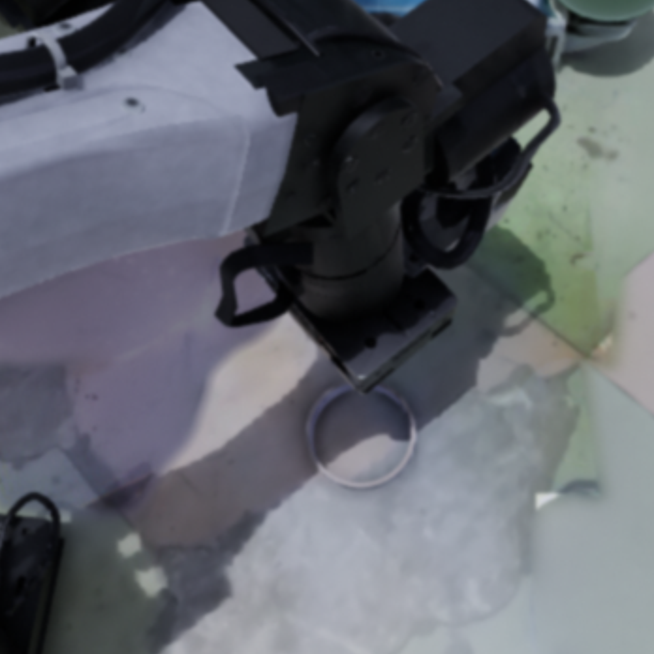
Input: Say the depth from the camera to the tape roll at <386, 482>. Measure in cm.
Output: 52.9
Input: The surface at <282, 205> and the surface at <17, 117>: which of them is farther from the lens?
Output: surface at <282, 205>
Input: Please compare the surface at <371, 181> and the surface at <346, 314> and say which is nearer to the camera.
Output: surface at <371, 181>
